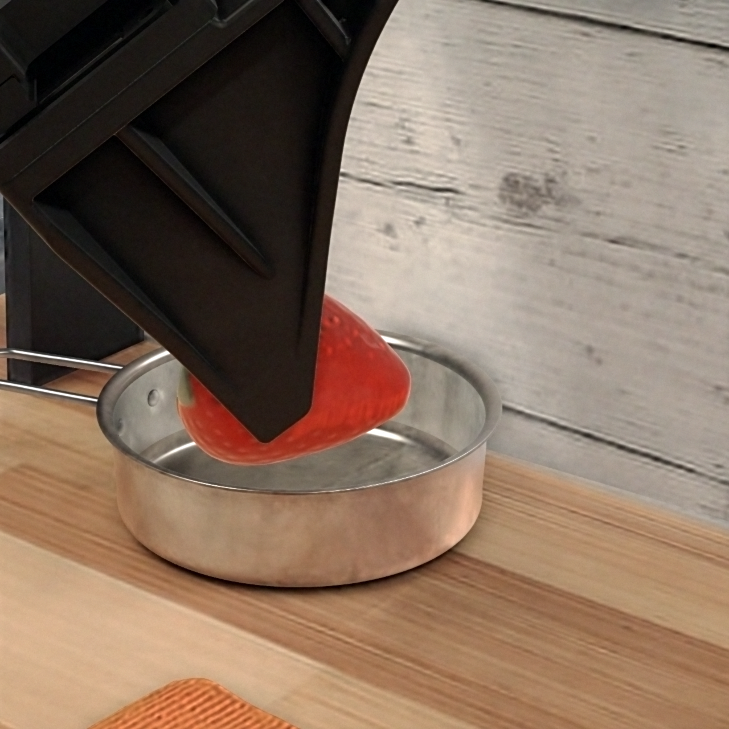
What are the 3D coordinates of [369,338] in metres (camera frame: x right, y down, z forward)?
(0.001, -0.005, 0.443)

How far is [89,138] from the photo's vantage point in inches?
14.96

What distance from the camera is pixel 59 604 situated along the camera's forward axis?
503 mm

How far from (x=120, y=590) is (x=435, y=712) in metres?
0.087

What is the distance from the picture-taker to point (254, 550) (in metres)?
0.502

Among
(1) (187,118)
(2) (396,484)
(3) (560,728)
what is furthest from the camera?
(2) (396,484)

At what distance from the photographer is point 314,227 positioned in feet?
1.343

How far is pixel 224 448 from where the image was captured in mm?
439

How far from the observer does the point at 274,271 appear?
1.364ft

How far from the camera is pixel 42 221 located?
0.386 metres

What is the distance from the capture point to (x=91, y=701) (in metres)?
0.465

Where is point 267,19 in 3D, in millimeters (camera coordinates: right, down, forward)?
(-17, -61, 393)

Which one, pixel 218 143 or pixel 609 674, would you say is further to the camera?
pixel 609 674

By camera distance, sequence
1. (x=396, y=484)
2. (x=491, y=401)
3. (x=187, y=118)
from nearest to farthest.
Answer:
(x=187, y=118), (x=396, y=484), (x=491, y=401)

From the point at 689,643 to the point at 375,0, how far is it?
18.0 centimetres

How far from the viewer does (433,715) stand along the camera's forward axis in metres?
0.461

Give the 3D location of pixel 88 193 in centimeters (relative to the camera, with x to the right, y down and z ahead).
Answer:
(-5.0, -3.1, 40.2)

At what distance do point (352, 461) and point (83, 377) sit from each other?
9.5cm

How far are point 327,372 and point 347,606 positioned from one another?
0.087 meters

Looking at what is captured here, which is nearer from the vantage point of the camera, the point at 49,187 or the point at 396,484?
the point at 49,187

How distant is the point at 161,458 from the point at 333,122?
191mm

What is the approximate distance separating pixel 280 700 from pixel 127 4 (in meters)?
0.151

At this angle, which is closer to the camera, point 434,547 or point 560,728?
point 560,728
